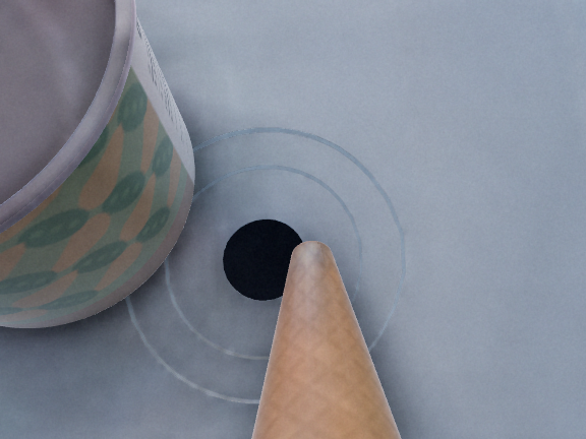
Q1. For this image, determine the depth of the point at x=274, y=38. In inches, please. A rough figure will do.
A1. 5 inches.

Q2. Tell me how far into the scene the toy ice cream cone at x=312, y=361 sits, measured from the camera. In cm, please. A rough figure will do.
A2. 9 centimetres.

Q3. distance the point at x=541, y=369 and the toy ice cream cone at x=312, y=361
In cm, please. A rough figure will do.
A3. 6 centimetres.

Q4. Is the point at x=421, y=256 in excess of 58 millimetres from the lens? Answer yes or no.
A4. Yes.

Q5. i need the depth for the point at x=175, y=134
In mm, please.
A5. 106 millimetres.

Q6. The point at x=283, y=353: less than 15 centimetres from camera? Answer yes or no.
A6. Yes.

